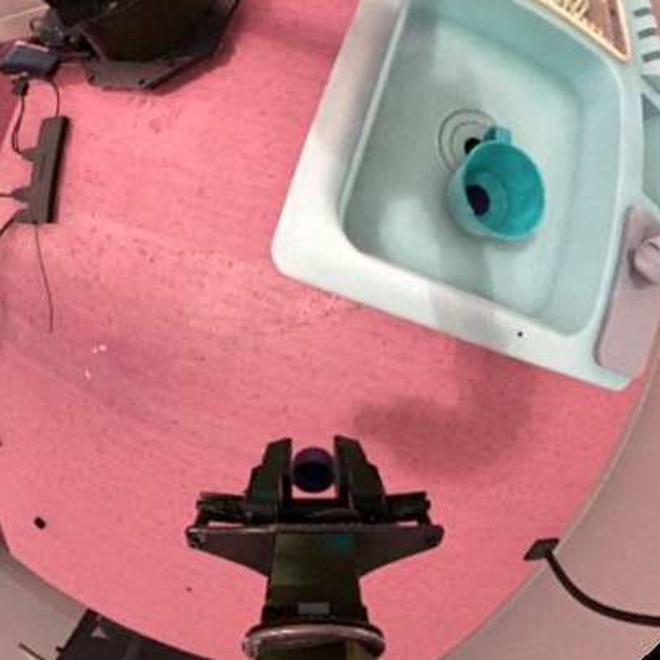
What depth does the camera see the small dark purple cap at (309, 469) at (centimeters)? Return JSON.
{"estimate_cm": 17}
I'd like the distance from the camera to the spot at (454, 231). Report lengths in centimeters. Return JSON.
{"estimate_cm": 22}
i need the depth for the light blue sink at (384, 234)
Report lengths in centimeters. Return JSON.
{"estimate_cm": 22}
Camera-to-dark rectangular block at (48, 178) range (centimeters)? Return JSON.
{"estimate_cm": 20}
For this photo, is the spot at (347, 159) or the spot at (409, 84) closer to the camera? Return JSON.
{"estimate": "spot at (347, 159)"}
In this picture, how far from the camera is the teal cup at (512, 165) (centimeters)? Return JSON.
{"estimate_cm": 18}
The blue slab at (31, 56) is how far from the camera (centimeters)? Return JSON.
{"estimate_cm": 13}
How far would I have to move to get from the dark rectangular block at (48, 178) to the blue slab at (31, 56) in a straight line (centimeters)? Return JSON.
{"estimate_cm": 12}
